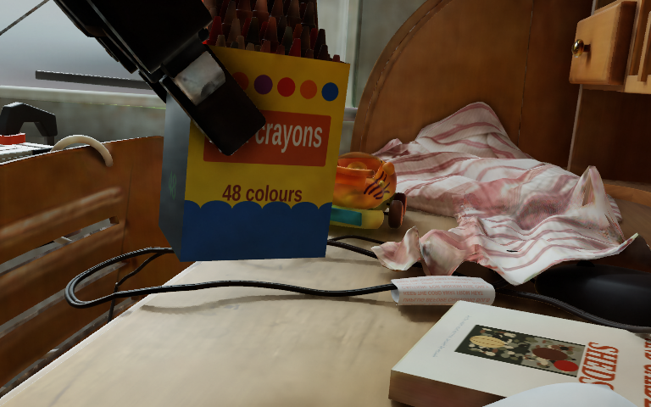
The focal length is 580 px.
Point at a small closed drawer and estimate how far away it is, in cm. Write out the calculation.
Pixel: (591, 64)
Edges: (594, 84), (607, 8)
Apparent span = √((607 − 594)² + (84 − 8)²) = 77 px
True span ≈ 8.6 cm
Depth = focal length × true span / apparent span = 580 × 8.6 / 77 = 64.8 cm
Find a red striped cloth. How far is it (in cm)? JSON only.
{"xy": [514, 185], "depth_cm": 61.1}
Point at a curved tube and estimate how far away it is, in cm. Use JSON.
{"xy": [108, 158], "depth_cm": 57.9}
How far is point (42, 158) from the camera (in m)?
0.517
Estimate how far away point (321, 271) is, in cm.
42.8
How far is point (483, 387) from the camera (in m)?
0.243
